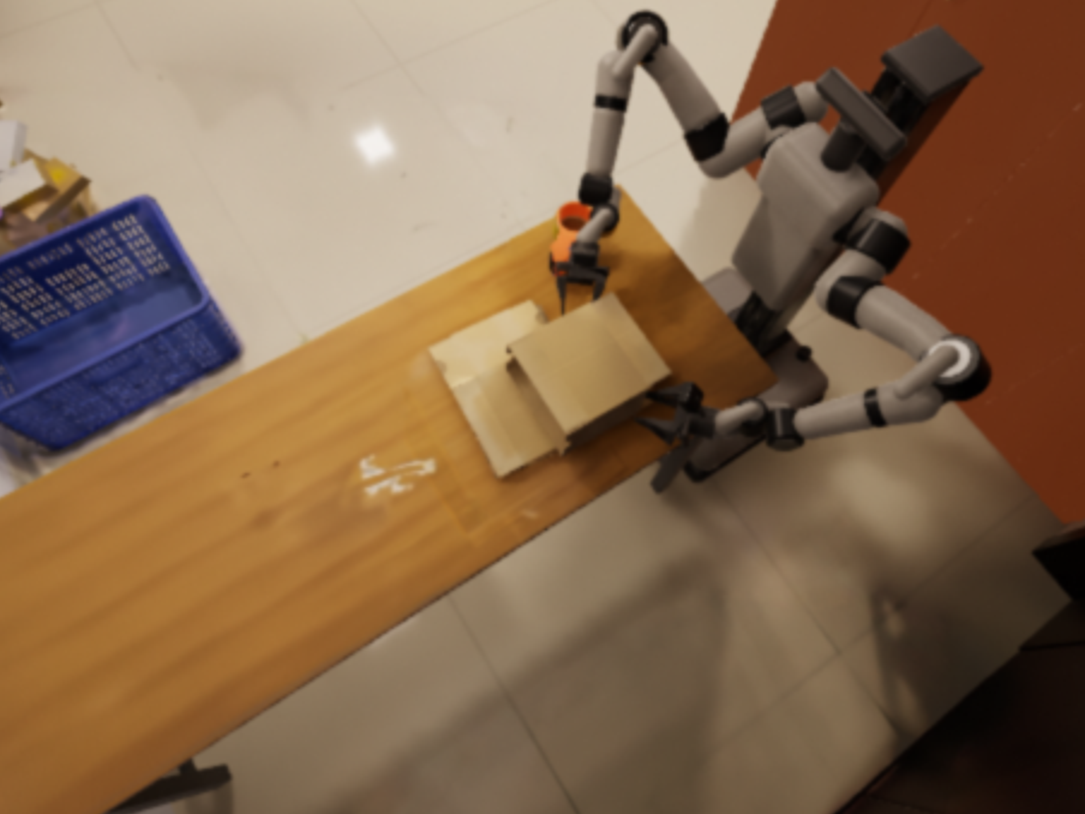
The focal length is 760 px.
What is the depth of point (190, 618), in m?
1.245
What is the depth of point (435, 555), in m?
1.312
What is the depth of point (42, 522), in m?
1.288
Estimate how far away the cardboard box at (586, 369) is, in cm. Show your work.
True size: about 25.0 cm
Opposite edges: (528, 403), (645, 336)
Size in pixels = sqrt((645 - 528)^2 + (403 - 336)^2) = 135 px
Depth = focal length * true size / size in pixels = 760 * 25.0 / 135 = 140.7 cm
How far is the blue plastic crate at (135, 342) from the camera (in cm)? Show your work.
True size: about 51.1 cm
Opposite edges: (30, 242), (120, 417)
Size in pixels = sqrt((120 - 30)^2 + (417 - 242)^2) = 197 px
Depth = focal length * true size / size in pixels = 760 * 51.1 / 197 = 197.1 cm
